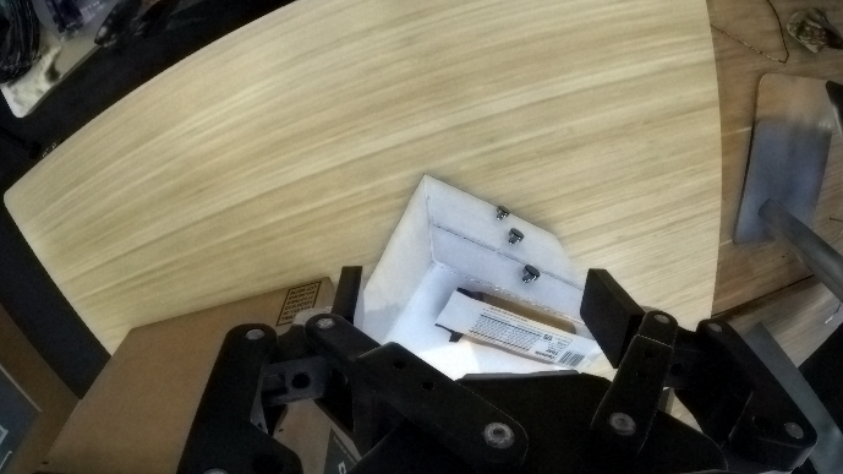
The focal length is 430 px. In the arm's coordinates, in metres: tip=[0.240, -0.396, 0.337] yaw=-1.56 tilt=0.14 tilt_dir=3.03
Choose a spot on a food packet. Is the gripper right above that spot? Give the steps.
Food packet: pixel (523, 328)
Where the gripper would land: (433, 120)
Offset right in the picture ~ 0.057 m
Offset up in the picture ~ -0.097 m
Picture right, in the arm's axes = (cos(yaw), sin(yaw)) = (cos(-1.56), sin(-1.56)) = (0.011, -1.000)
Picture up, in the arm's axes = (-sin(yaw), cos(yaw)) = (1.000, 0.011)
Move = offset right * picture right + offset up * picture up = 0.057 * (0.011, -1.000) + (-0.097) * (1.000, 0.011) = (-0.096, -0.058) m
Target = tip + move = (0.240, -0.396) + (-0.096, -0.058) = (0.144, -0.454) m
Length of the move = sqrt((-0.096)**2 + (-0.058)**2) = 0.112 m
Lined up (within 0.02 m)? 0.112 >= 0.02, so no
